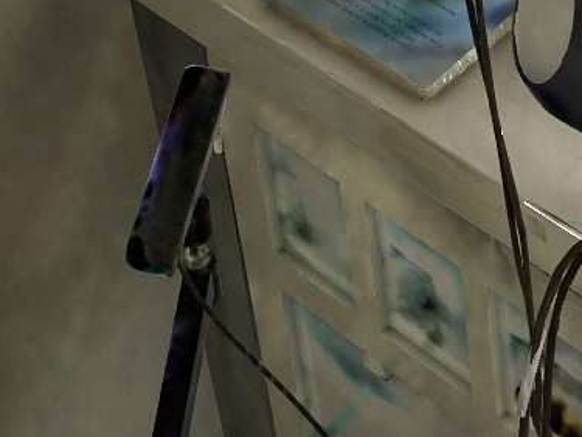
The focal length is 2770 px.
what depth is the point at 205,406 at
(Unit: metres) Number only.
2.60
The point at 309,217 to the point at 155,8, how far (metres)? Number only.
0.23
Estimate, in the real 3D scene, the distance from the point at 205,406 to the point at 132,301. (Unit: metres) Number only.
0.21
I want to know how far the point at 556,214 is from the camera. (Unit: metres) Number only.
1.87
What's the depth of the point at 132,301 in this frame (metres)? Number only.
2.42
So how far away from us is the point at 155,8 in this picture (metres)? Number only.
2.12
Camera distance of the point at 117,158 (metres)? Number only.
2.30
